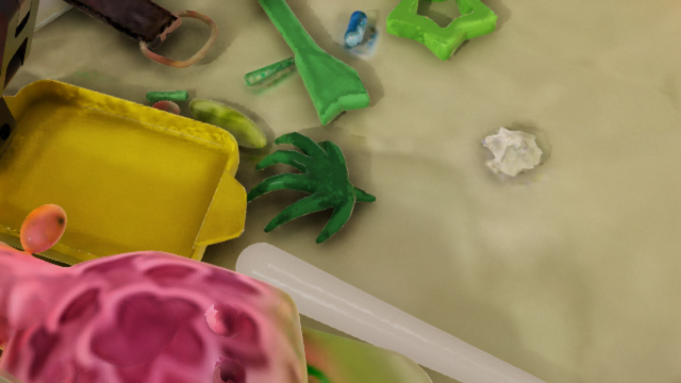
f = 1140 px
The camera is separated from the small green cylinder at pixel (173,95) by 473 mm.
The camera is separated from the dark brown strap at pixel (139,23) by 490 mm.
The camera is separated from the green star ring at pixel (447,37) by 488 mm.
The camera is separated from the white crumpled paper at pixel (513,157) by 453 mm.
